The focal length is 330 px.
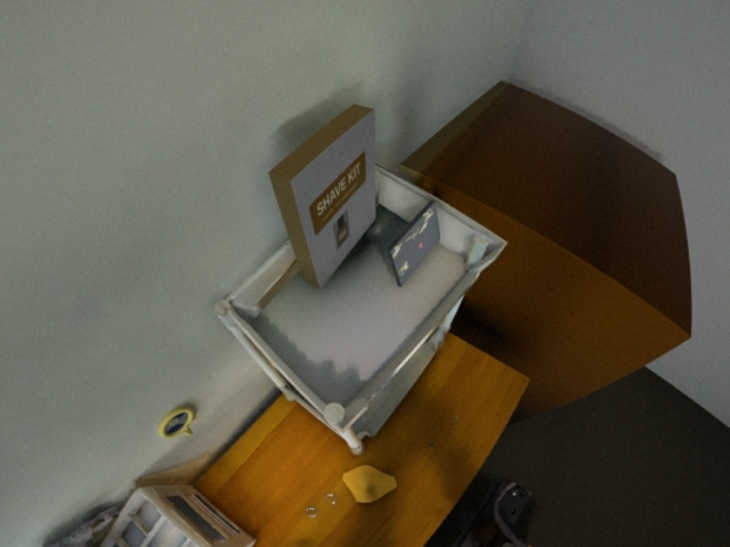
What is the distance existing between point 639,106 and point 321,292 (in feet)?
3.487

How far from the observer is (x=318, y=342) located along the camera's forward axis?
1.204 feet

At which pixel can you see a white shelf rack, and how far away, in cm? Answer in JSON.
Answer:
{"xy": [365, 360], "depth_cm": 35.4}

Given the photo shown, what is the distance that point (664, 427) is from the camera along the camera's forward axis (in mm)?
1073

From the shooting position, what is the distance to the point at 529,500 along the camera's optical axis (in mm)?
1002

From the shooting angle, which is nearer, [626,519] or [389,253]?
[389,253]

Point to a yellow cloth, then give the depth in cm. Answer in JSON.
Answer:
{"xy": [368, 487], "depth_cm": 48.7}

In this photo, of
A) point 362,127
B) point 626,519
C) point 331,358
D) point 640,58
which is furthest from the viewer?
point 626,519

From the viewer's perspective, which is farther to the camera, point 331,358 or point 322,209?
point 331,358

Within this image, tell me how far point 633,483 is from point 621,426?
317 mm

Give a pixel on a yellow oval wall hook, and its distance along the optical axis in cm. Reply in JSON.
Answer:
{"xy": [179, 417], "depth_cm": 37.2}

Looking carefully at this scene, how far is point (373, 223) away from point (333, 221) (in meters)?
0.117

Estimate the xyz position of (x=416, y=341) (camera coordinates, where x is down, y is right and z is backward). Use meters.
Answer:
(0.074, 0.056, -0.347)

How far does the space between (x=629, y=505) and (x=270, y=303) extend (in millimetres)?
1806

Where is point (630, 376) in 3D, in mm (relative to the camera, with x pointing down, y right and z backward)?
(544, 1397, -1258)

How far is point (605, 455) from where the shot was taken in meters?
1.062

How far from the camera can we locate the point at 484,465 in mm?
1109

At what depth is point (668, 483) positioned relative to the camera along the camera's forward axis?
898mm

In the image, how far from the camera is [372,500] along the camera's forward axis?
0.472m

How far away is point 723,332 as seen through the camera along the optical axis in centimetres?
80.3
